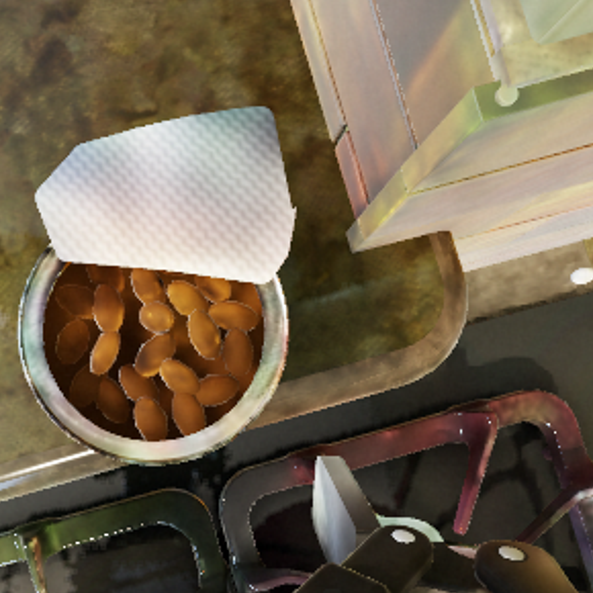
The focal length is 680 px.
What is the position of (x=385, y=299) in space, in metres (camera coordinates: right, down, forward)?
(0.034, 0.003, 0.287)

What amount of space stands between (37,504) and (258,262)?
0.908 ft

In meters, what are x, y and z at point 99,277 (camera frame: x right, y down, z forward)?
(-0.066, -0.006, 0.220)

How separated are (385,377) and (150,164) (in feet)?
0.44

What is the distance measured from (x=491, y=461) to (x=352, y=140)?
26.9 centimetres

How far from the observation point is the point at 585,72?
0.604ft

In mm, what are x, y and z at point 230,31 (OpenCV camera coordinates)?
(-30, -108, 297)

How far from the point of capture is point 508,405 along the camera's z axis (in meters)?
0.44

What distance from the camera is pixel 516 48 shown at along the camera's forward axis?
0.584ft

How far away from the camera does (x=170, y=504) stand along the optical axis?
1.266 feet

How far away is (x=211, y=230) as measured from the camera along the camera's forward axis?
20.7 centimetres

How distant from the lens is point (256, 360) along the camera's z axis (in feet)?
0.76

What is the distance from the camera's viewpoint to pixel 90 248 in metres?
0.20

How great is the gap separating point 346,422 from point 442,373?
0.232ft

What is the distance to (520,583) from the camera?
0.12 m

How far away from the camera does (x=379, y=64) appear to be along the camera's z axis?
23.9cm

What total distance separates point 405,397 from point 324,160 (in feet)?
0.69
